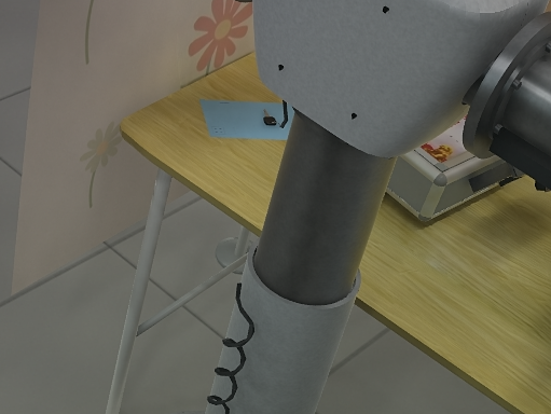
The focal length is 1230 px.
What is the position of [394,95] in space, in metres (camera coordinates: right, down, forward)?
(0.128, -0.121, 1.337)

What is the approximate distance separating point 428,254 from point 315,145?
1.838 ft

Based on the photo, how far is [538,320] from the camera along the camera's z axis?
1.914 m

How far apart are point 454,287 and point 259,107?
1.666 feet

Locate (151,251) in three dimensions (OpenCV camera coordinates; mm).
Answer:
(-226, 82, 2243)

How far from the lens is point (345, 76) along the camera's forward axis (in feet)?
4.488

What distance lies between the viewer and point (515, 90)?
1.287 m

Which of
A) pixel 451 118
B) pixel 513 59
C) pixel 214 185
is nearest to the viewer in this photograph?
pixel 513 59

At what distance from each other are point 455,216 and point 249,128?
384 millimetres

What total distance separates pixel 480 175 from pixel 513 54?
76.0cm

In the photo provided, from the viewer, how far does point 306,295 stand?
1616 millimetres

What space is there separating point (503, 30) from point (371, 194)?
1.033ft

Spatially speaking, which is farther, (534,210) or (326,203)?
(534,210)

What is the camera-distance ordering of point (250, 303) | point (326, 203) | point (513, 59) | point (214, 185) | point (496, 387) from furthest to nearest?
point (214, 185)
point (496, 387)
point (250, 303)
point (326, 203)
point (513, 59)

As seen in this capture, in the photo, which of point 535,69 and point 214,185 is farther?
point 214,185

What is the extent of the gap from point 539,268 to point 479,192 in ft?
0.570

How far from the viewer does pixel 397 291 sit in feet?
6.220

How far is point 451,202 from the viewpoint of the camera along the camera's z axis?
203.9 centimetres

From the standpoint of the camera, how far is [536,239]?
2073mm

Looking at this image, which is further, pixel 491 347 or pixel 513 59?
pixel 491 347

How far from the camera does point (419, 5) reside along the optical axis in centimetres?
126.7

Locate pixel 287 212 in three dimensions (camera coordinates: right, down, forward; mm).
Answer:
(15, 8, 1557)

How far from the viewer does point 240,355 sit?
65.51 inches
